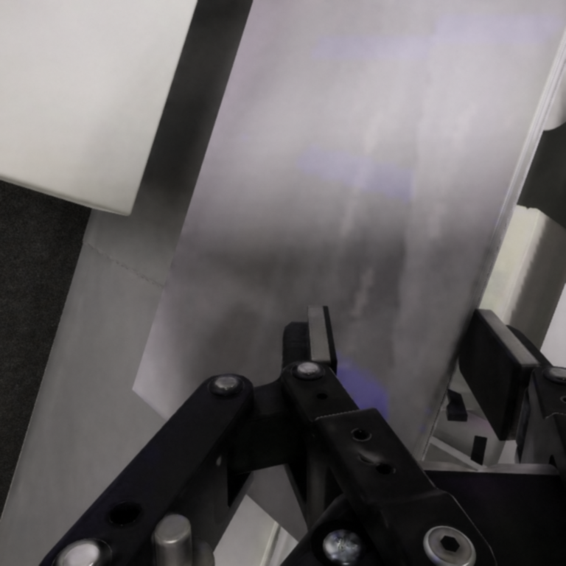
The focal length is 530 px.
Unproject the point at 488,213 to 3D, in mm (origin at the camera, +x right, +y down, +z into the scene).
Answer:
(60, -20, 154)

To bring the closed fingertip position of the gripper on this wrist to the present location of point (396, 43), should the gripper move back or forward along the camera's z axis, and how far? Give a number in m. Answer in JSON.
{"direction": "forward", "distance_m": 0.021}

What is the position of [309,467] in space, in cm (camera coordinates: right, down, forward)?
(0.5, 3.6, 10.4)

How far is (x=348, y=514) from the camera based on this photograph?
0.272 feet

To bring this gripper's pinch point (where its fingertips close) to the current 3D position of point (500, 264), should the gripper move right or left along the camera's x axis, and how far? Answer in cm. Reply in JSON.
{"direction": "right", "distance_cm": 12.8}

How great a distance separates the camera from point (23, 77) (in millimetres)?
139

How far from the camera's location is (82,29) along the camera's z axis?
0.14 meters

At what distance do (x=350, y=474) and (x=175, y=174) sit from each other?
0.60 m

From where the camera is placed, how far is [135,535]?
3.03 inches

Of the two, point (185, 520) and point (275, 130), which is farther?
point (275, 130)

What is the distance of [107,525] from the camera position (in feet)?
0.26

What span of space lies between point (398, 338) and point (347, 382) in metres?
0.02

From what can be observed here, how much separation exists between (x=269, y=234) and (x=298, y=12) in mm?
99

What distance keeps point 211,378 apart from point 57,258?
883mm

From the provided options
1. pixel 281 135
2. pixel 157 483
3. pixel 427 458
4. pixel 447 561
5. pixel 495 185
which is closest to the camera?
pixel 447 561

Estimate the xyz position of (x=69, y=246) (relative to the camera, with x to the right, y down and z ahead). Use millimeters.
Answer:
(-373, -64, 923)

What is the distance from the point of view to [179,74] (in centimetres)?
68.1

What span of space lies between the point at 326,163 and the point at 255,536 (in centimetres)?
37.1

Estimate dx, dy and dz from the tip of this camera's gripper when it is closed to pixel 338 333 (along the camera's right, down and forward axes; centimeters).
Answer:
(-1.5, 0.1, 1.7)

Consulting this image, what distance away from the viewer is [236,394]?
0.11 meters

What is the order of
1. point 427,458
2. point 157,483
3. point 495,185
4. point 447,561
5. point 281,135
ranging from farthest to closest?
1. point 427,458
2. point 281,135
3. point 495,185
4. point 157,483
5. point 447,561

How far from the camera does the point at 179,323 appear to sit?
0.25 metres

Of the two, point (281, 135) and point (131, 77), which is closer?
point (131, 77)

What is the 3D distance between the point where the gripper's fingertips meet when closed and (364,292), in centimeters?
1.9

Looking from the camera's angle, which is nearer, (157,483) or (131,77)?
(157,483)

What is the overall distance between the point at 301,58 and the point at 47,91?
11.5 centimetres

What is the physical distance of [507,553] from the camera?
7.6cm
